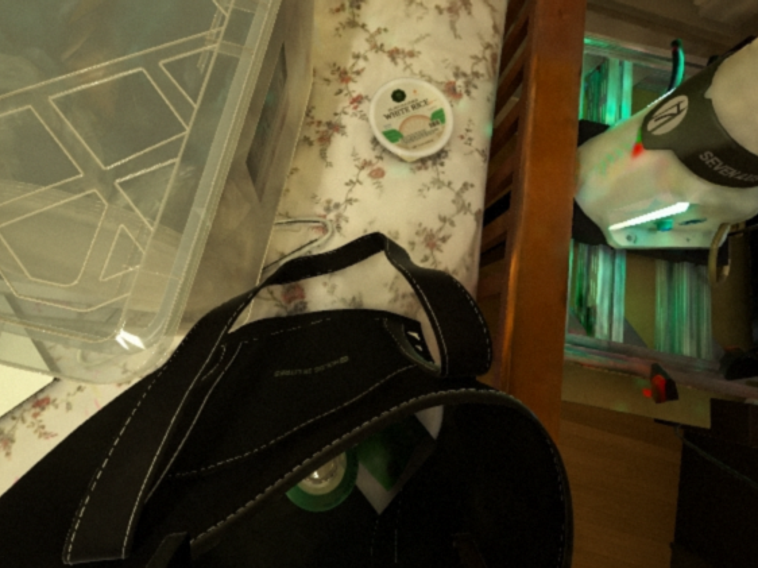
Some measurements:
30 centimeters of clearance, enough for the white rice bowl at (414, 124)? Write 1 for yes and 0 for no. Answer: 1
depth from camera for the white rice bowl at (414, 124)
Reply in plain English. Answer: The camera sees the white rice bowl at (414, 124) at a depth of 18.9 inches.
